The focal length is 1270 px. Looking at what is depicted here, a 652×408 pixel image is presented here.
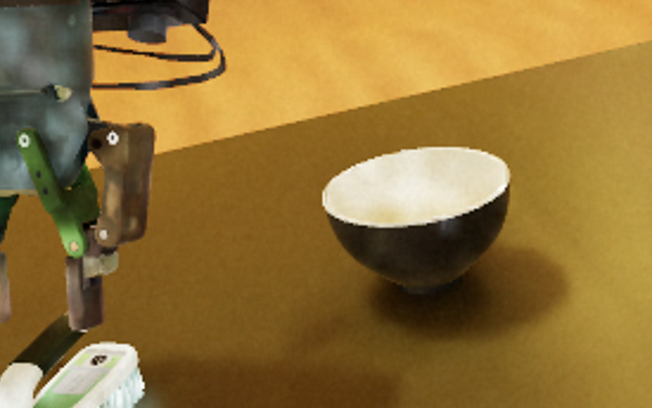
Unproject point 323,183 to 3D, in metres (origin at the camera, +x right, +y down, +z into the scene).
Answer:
(-0.002, -0.016, 0.978)

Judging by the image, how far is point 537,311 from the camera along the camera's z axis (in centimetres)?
74.6

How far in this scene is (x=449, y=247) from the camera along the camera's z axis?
0.740m

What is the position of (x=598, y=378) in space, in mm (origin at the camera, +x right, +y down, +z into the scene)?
(141, 90, 672)

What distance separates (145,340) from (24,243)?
0.722ft

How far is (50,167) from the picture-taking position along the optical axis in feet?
2.046

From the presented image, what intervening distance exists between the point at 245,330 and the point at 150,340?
0.199 ft

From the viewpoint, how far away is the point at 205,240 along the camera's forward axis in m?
0.916

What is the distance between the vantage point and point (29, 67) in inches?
23.83

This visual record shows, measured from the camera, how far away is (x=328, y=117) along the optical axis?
1116mm

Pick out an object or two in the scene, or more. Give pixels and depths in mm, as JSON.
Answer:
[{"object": "white scrub brush", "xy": [74, 394], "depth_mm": 684}, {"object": "bowl", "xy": [378, 205], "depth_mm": 830}]

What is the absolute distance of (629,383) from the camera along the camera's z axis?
664mm

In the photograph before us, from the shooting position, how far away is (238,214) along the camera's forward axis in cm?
95.0
